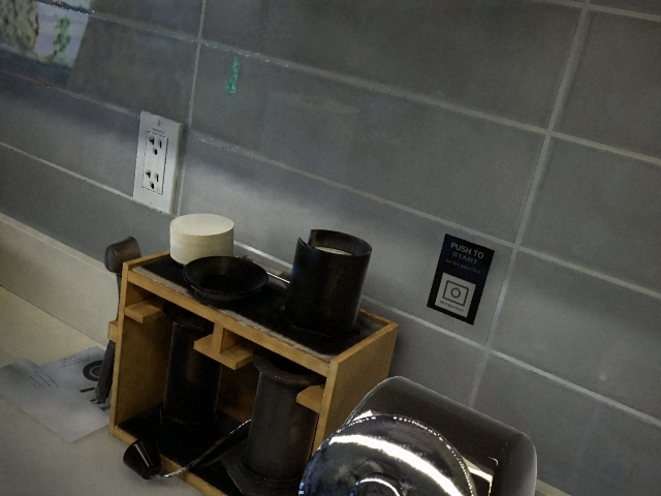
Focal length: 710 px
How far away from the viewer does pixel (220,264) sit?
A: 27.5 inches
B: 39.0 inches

A

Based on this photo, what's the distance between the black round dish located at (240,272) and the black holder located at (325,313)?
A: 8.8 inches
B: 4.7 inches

B

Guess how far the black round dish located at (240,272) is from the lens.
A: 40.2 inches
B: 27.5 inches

B

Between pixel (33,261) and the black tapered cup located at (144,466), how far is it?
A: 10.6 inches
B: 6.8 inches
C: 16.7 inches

C

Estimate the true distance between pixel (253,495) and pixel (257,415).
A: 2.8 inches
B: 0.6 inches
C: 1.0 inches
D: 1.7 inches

A

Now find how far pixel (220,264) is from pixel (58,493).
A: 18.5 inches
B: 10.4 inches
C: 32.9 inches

B

